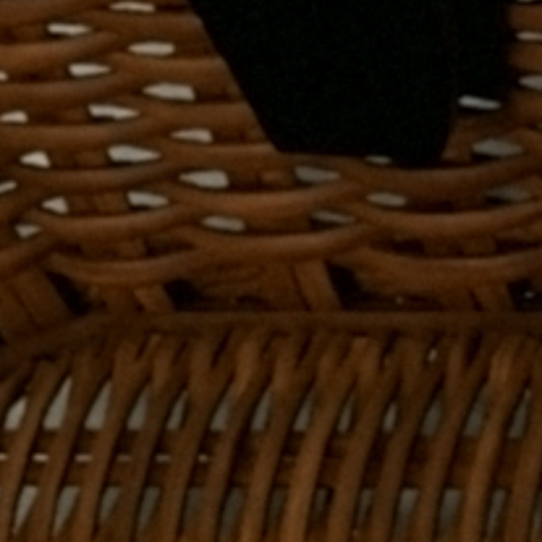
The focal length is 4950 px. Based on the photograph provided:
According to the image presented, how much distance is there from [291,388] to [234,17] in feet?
0.172

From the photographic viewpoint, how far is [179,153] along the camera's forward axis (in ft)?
1.843

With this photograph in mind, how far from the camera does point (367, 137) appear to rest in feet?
1.747

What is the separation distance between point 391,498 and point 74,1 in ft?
0.217

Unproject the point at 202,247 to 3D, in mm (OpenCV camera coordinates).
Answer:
(-8, -3, 569)

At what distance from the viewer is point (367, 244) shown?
56.1cm

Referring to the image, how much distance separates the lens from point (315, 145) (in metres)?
0.536

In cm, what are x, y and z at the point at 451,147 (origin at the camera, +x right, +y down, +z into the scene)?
(2.0, -1.4, 54.5)

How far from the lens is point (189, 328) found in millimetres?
577

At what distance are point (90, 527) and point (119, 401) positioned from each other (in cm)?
1.6

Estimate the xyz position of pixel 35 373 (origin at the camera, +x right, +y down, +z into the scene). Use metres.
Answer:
(-0.028, 0.012, 0.581)

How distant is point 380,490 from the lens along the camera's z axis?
54.6 centimetres

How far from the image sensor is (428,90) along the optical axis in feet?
1.722

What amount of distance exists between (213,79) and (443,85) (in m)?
0.037

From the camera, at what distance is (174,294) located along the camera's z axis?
58.5cm

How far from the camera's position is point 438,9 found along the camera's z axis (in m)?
0.516
